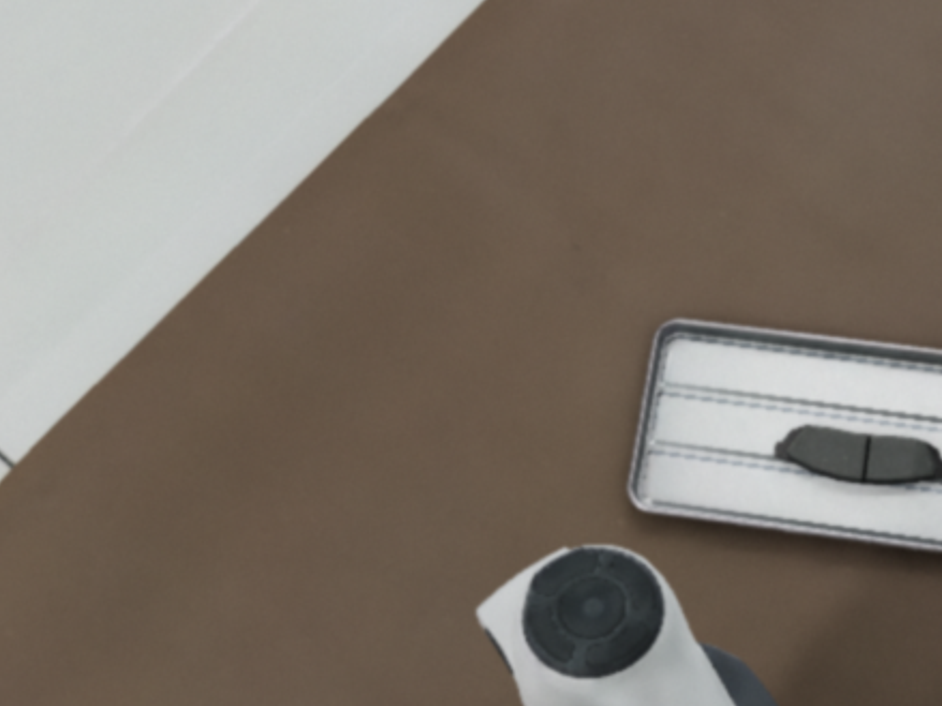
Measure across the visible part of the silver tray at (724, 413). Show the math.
Physical size ≈ 14.4 cm
Edges: (798, 532), (822, 335)
Size in pixels = √((822 − 798)² + (532 − 335)²) = 198 px
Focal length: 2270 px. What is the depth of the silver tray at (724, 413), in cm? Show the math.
Distance = focal length × physical size / size in pixels = 2270 × 14.4 / 198 = 165.1 cm
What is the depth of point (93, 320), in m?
1.66
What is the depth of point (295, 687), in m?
1.55
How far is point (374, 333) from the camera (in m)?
1.64
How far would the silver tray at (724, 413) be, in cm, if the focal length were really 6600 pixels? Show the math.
Distance = focal length × physical size / size in pixels = 6600 × 14.4 / 198 = 480.0 cm
